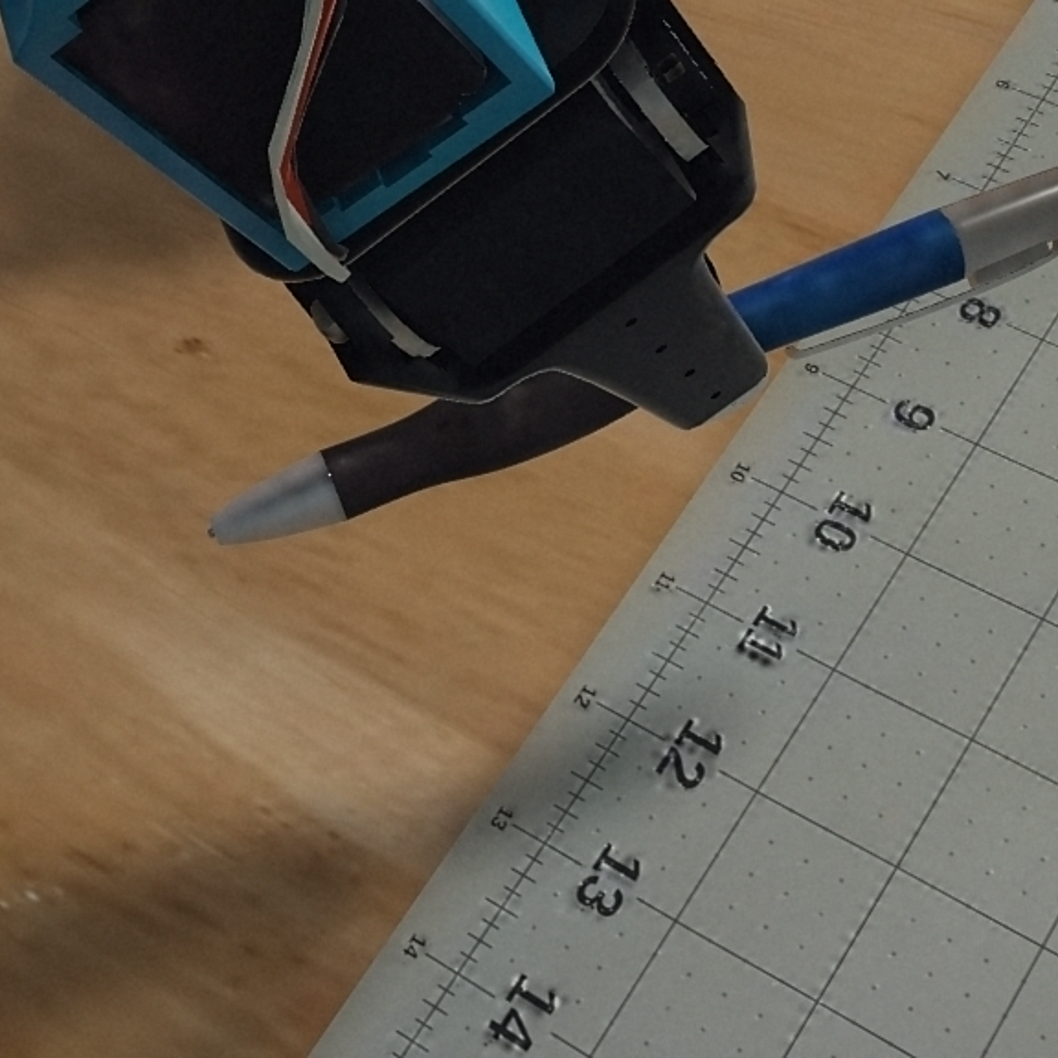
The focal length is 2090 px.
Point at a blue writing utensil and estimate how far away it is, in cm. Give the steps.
Pixel: (983, 230)
Edge pixels: (920, 214), (955, 302)
Size in the image = sqrt((955 - 920)^2 + (302 - 214)^2) = 95 px
Actual size: about 1.3 cm
Depth = focal length * actual size / size in the image = 2090 * 1.3 / 95 = 28.6 cm
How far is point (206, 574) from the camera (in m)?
0.378
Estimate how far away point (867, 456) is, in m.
0.371
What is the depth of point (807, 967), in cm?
32.6
